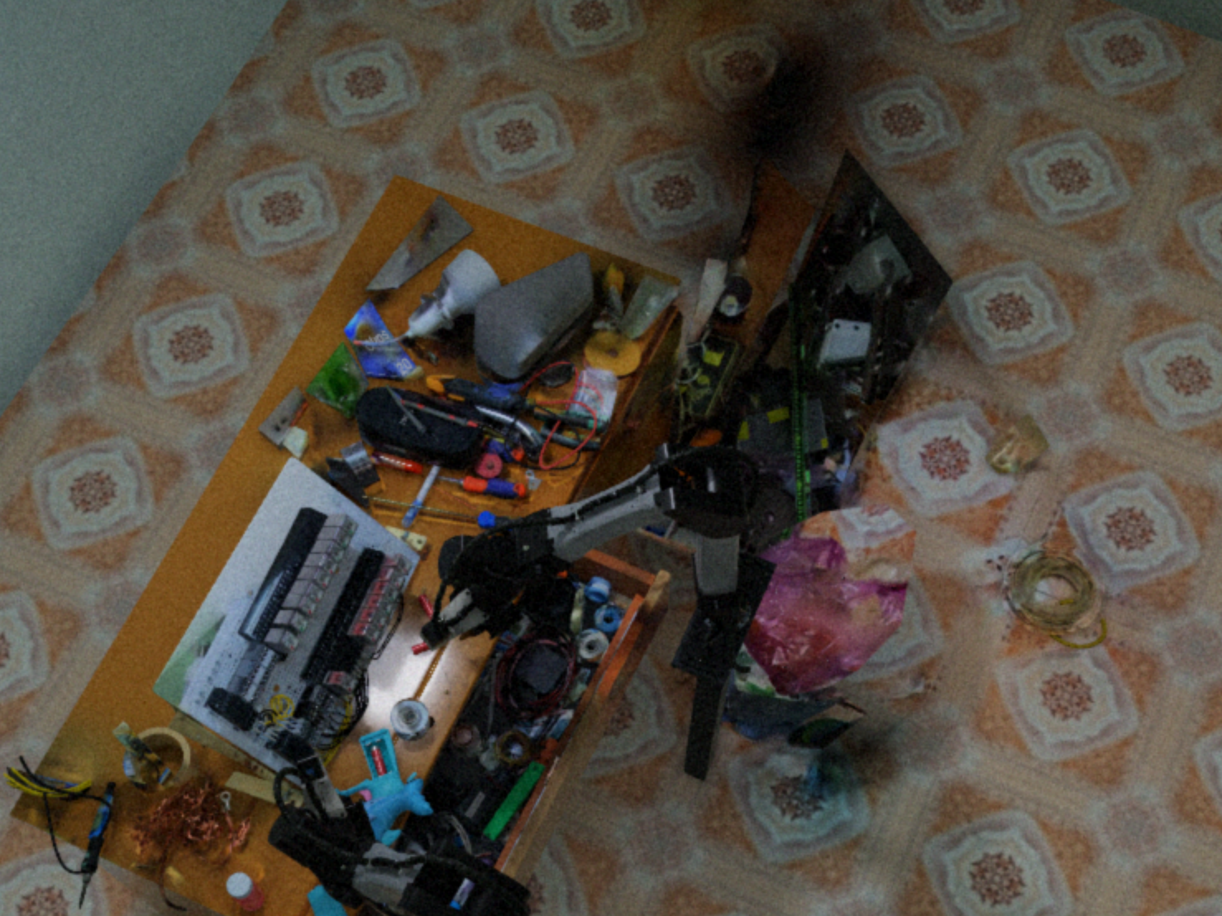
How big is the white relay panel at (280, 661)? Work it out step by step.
Real size ≈ 40.9 cm
Opposite edges: (225, 755), (368, 515)
Size in pixels = sqrt((368 - 225)^2 + (755 - 515)^2) = 279 px
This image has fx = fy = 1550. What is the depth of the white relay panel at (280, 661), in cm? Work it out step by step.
Distance = focal length * real size / size in pixels = 1550 * 40.9 / 279 = 227.2 cm
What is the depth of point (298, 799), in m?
2.222
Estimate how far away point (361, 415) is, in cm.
237.6
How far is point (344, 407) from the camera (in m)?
2.436
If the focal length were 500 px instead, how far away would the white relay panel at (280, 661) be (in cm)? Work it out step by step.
Distance = focal length * real size / size in pixels = 500 * 40.9 / 279 = 73.3 cm
